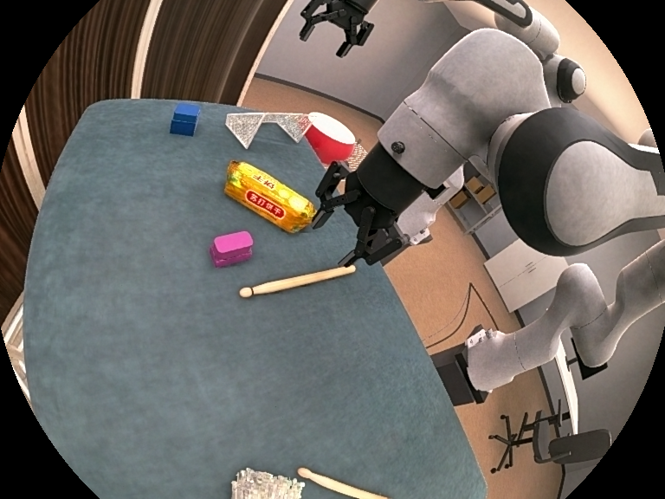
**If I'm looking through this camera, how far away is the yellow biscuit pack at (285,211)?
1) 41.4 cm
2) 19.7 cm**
1

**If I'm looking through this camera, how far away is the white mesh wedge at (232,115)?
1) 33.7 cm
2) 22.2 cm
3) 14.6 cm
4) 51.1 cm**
4

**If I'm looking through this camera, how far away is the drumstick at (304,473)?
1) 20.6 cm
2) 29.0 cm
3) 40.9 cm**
1

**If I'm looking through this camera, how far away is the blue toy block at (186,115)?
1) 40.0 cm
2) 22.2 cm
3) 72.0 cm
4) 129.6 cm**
1

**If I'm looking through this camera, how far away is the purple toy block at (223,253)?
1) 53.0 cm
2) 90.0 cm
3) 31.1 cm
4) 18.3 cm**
3

